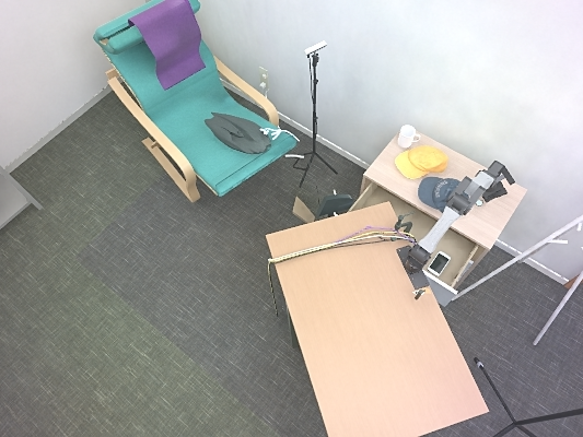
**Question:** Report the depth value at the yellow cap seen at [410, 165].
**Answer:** 7.6 feet

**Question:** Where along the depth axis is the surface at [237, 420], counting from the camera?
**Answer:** 7.9 feet

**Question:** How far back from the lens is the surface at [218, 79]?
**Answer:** 9.9 feet

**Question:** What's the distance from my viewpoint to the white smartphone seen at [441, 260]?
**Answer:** 7.5 feet

